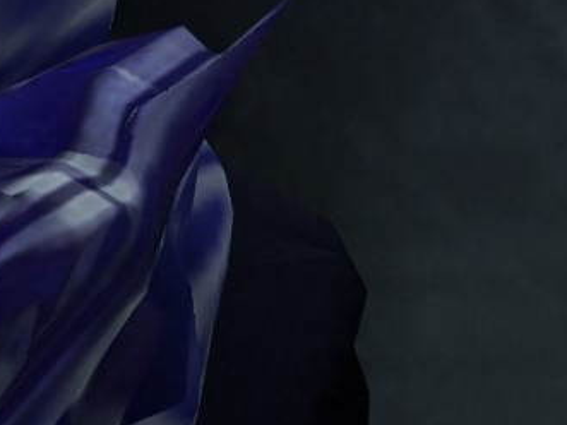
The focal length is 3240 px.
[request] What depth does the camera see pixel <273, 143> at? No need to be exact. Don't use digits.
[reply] forty-five centimetres
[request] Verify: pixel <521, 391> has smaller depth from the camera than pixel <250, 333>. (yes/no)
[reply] no
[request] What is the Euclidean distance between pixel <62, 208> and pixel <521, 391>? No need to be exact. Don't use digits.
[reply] sixteen centimetres
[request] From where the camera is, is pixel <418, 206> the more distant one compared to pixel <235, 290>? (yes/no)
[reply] yes
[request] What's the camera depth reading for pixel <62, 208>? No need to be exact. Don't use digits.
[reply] thirty centimetres
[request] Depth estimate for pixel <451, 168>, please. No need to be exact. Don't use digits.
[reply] forty-three centimetres
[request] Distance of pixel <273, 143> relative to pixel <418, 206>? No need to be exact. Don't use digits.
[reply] two centimetres
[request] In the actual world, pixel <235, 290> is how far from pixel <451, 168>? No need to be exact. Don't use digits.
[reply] seven centimetres
